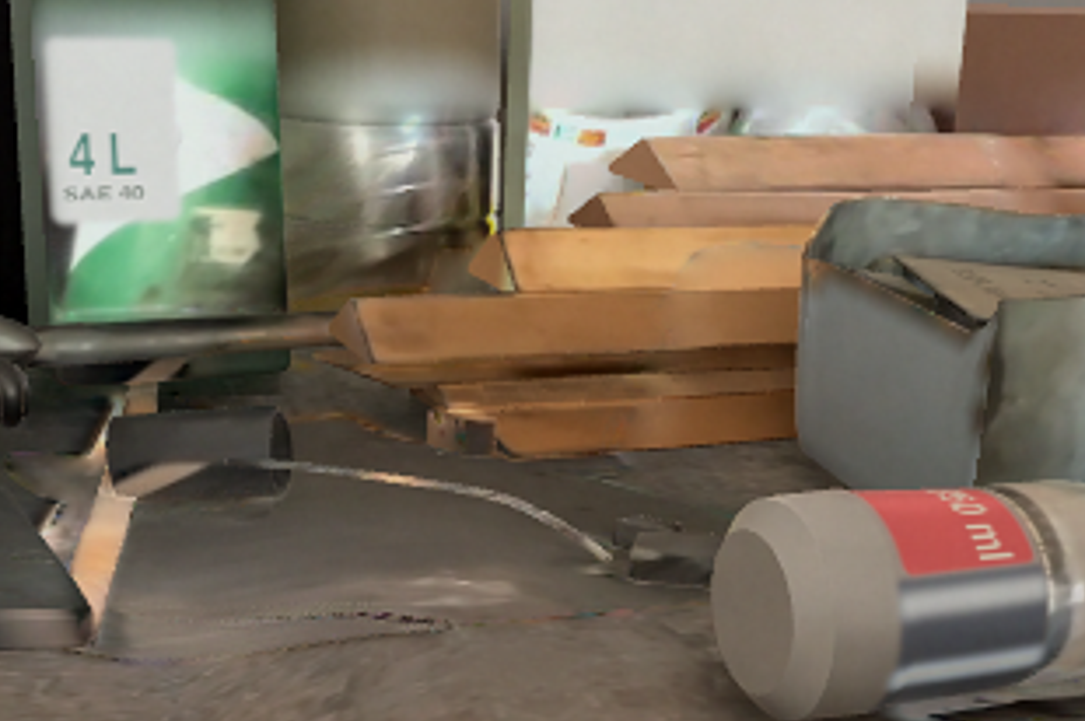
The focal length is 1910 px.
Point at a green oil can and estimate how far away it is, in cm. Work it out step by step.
Location: (145, 54)
Edge pixels: (14, 91), (276, 79)
Apparent size = sqrt((276 - 14)^2 + (91 - 79)^2) = 262 px
True size ≈ 11.7 cm
Depth = focal length * true size / apparent size = 1910 * 11.7 / 262 = 85.3 cm
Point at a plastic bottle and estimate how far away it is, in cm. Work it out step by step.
Location: (992, 561)
Edge pixels: (953, 490), (978, 692)
Apparent size = sqrt((978 - 953)^2 + (692 - 490)^2) = 204 px
True size ≈ 5.8 cm
Depth = focal length * true size / apparent size = 1910 * 5.8 / 204 = 54.3 cm
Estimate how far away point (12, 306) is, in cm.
98.9
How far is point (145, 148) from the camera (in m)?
0.839
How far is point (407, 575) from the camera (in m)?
0.663
